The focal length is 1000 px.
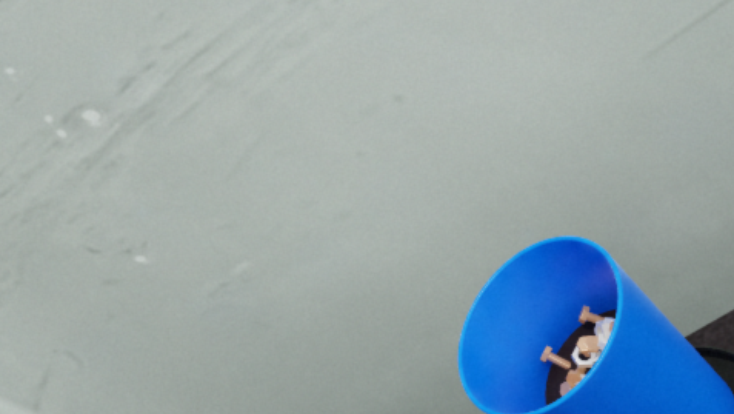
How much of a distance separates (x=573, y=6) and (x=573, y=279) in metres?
0.38

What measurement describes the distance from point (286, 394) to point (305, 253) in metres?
0.18

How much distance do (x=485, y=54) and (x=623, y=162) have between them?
15.1 cm

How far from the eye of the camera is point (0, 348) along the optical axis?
86.4 cm

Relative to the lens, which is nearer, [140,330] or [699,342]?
[699,342]

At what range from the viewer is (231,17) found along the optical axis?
656 mm

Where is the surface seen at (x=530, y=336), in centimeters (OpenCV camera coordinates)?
(5.5, 4.3, 33.2)

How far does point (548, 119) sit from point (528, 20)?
0.282ft

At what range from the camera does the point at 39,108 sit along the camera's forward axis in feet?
2.29

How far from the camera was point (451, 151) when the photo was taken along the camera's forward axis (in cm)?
73.8

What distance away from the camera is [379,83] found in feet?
2.28

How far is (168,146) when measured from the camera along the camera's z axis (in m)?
0.72

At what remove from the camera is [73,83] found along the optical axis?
2.250 feet

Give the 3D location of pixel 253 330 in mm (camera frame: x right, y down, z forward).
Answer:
(-98, 106, 862)

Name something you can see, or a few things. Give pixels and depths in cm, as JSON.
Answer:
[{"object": "blue cup", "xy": [630, 396], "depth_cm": 28.2}]

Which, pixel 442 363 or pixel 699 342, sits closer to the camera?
pixel 699 342

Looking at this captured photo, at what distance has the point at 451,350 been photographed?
0.89 meters
